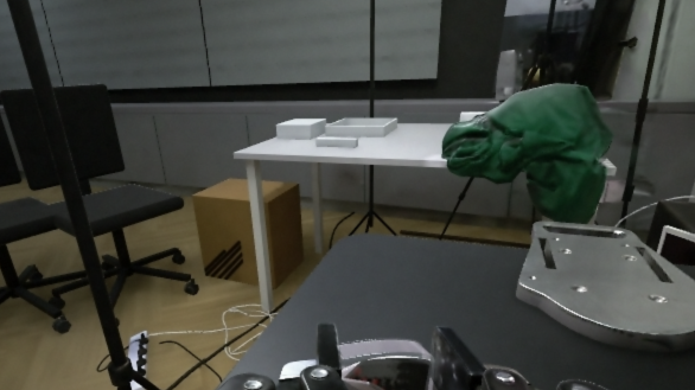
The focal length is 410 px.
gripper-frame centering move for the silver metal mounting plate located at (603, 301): right: 0.275 m; down: 0.071 m
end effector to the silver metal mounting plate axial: 0.246 m
